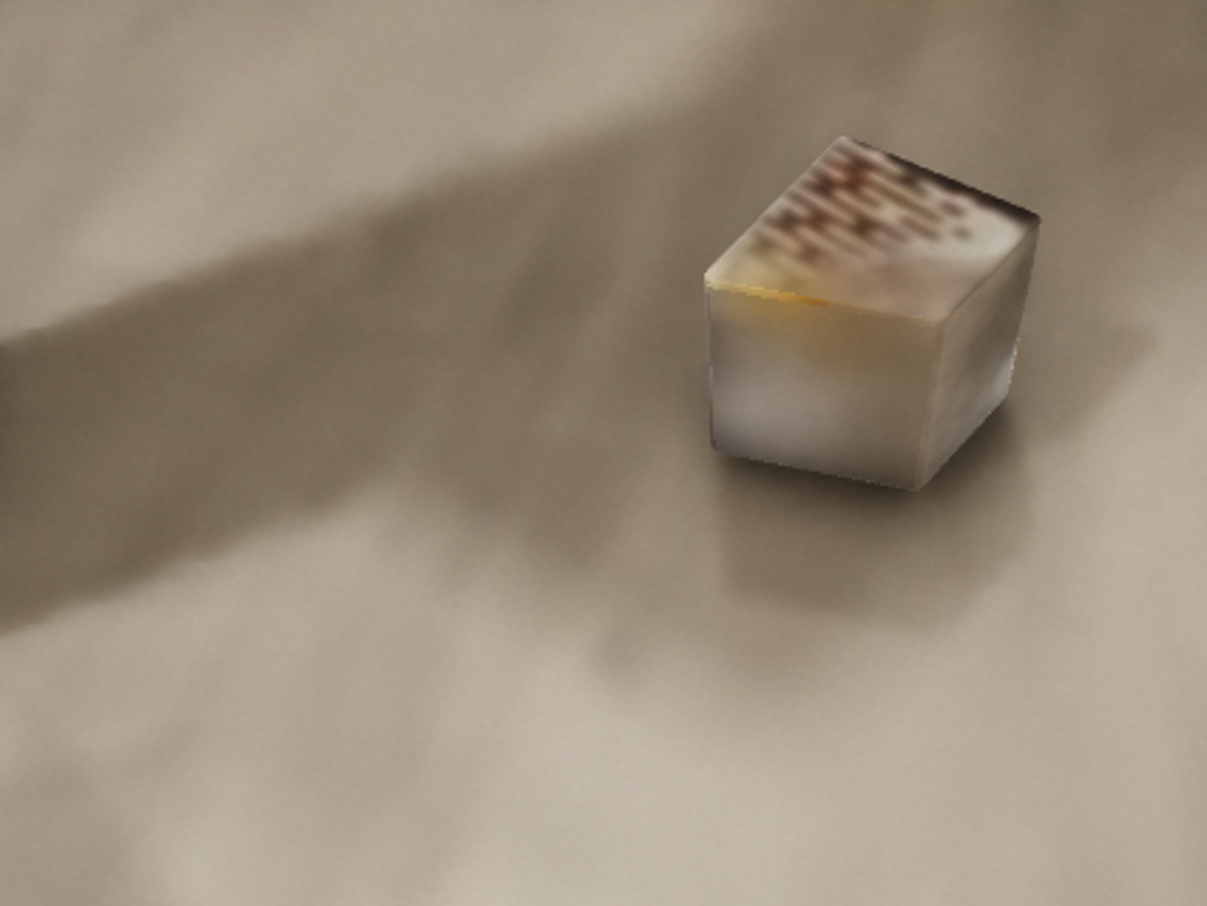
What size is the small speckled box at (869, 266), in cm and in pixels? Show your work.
Real size: about 5.1 cm
Opposite edges: (828, 474), (892, 153)
Size in the image = sqrt((892 - 828)^2 + (474 - 153)^2) = 327 px
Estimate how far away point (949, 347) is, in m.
0.24
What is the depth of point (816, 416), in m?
0.26
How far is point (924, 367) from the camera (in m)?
0.24
